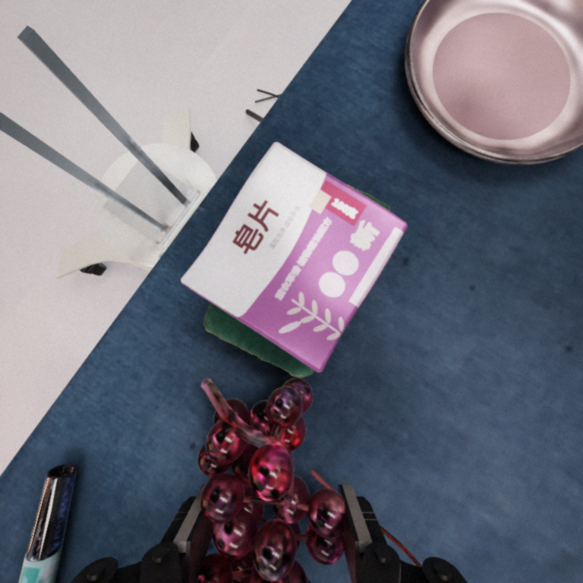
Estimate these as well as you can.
distance from the point at (501, 128) to the metal plate seen at (527, 163) - 3.2 centimeters.
distance from the point at (365, 549) to the purple box seen at (291, 250) - 11.3 centimeters.
the purple box seen at (291, 250) depth estimate - 10.2 centimeters.
the metal plate seen at (527, 163) depth from viewpoint - 16.4 centimeters.
the point at (175, 279) compared to the point at (365, 549), nearer - The point at (365, 549).
closer to viewer the point at (278, 464) vs the point at (501, 128) - The point at (278, 464).
the point at (432, 428) depth - 16.5 centimeters.
